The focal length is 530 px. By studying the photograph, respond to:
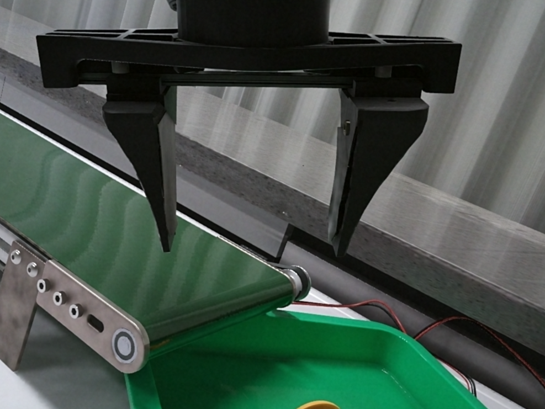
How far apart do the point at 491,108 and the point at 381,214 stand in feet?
1.802

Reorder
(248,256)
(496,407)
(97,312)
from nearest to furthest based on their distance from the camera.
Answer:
(97,312) < (248,256) < (496,407)

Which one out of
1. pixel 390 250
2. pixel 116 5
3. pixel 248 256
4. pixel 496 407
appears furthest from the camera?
pixel 116 5

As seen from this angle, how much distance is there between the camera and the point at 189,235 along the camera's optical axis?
0.389 m

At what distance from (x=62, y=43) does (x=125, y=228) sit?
0.612ft

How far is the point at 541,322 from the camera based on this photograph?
44.4 cm

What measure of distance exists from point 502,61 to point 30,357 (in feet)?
3.150

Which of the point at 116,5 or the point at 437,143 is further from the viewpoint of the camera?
the point at 116,5

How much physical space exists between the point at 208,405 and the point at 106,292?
10.3 centimetres

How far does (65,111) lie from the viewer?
30.88 inches

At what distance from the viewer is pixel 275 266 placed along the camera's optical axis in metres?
0.397

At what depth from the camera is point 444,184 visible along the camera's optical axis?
106.3 centimetres

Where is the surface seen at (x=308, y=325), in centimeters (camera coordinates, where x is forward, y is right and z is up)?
(40.6, 2.8, -9.3)

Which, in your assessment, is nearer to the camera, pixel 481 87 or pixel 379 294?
pixel 379 294

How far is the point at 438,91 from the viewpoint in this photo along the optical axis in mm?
206

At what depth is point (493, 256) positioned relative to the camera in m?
0.579

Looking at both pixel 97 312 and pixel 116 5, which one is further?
pixel 116 5

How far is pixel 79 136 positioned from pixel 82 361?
0.514 meters

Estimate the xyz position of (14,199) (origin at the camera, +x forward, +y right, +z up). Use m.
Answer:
(0.344, -0.167, 0.003)

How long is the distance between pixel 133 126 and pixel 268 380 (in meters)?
0.237

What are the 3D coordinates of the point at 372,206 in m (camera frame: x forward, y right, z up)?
(0.620, 0.118, -0.002)

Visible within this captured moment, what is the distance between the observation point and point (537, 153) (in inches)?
38.05

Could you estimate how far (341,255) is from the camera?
0.235 m
